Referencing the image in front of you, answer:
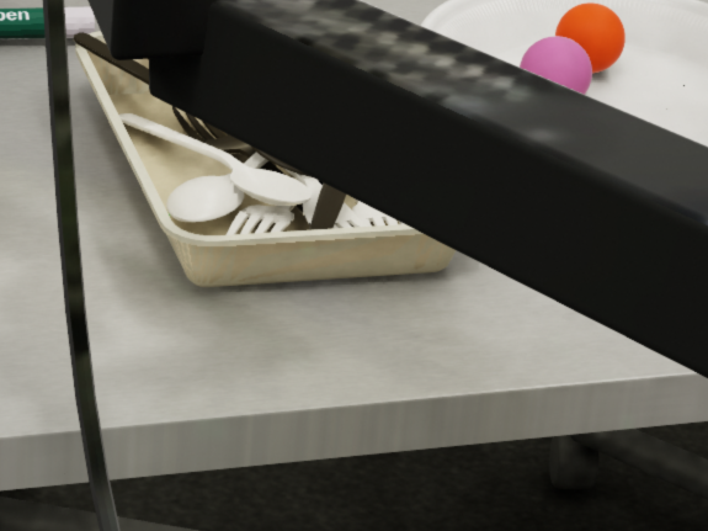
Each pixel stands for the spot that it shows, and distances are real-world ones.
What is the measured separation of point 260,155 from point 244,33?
675 millimetres

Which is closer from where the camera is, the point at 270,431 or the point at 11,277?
the point at 270,431

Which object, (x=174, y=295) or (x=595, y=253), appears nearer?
(x=595, y=253)

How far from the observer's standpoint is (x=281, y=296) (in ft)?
3.577

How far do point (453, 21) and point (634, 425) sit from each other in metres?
0.345

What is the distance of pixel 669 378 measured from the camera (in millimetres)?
1059

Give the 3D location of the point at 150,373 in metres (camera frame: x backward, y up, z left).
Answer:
(-1.023, -0.047, 0.088)

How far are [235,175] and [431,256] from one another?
110 millimetres

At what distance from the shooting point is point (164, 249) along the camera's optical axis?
1.119m

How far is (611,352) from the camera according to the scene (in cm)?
107.1

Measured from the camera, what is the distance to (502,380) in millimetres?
1043

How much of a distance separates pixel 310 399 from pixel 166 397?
62 millimetres

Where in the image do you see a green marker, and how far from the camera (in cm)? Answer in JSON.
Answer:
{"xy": [10, 17], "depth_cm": 129.7}

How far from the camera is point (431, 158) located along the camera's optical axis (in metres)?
0.465

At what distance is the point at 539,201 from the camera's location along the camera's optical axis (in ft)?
1.458

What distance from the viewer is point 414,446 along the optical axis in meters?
1.036

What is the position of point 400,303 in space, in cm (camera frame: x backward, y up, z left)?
(-109.4, -1.8, -2.2)

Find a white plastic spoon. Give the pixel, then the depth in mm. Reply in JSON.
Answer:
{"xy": [217, 197], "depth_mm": 1124}

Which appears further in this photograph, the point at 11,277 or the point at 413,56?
the point at 11,277
